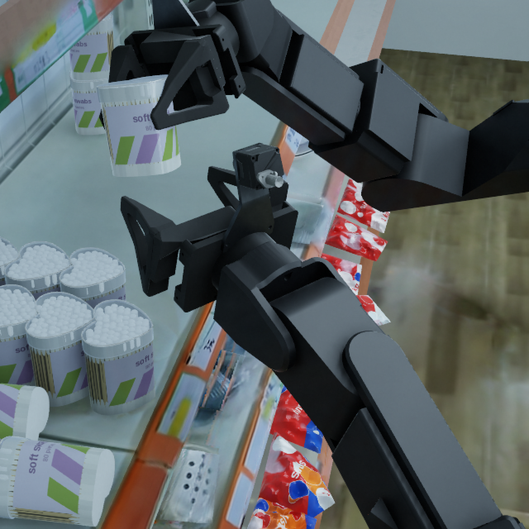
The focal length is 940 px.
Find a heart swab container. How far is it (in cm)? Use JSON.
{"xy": [78, 498], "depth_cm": 67.2}
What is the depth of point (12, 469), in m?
0.679
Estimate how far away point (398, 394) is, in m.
0.611
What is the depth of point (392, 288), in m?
2.701
